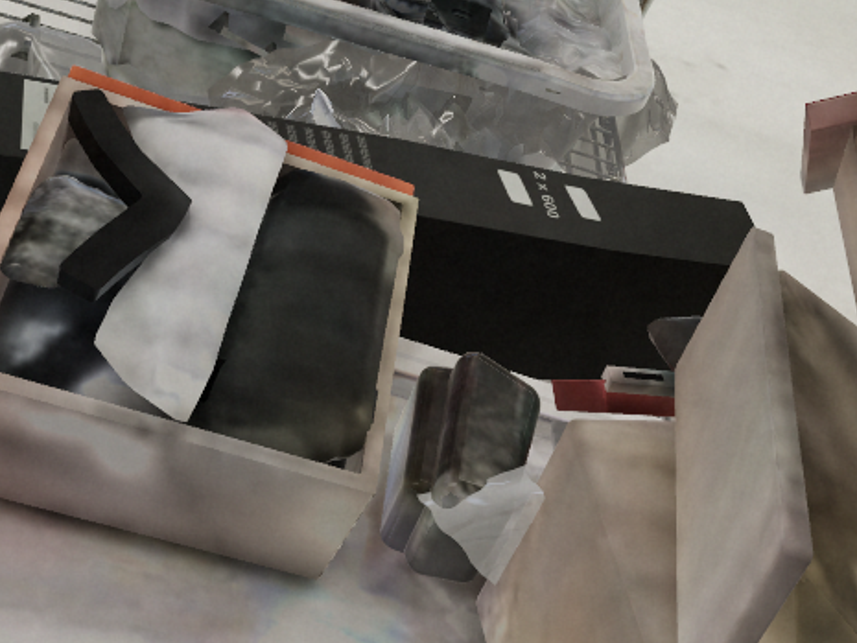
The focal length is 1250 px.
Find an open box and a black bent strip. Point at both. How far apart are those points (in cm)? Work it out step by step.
Open box: pixel (111, 444), depth ≈ 37.0 cm
Black bent strip: pixel (85, 280), depth ≈ 37.6 cm
Gap in the image plane ≈ 5.0 cm
Depth gap = 37.6 - 37.0 = 0.6 cm
Total distance = sqrt(gap in the image plane^2 + depth gap^2) = sqrt(5.0^2 + 0.6^2) = 5.0 cm
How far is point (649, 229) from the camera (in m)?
0.72
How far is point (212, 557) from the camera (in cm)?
41.5
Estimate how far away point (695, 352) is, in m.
0.38
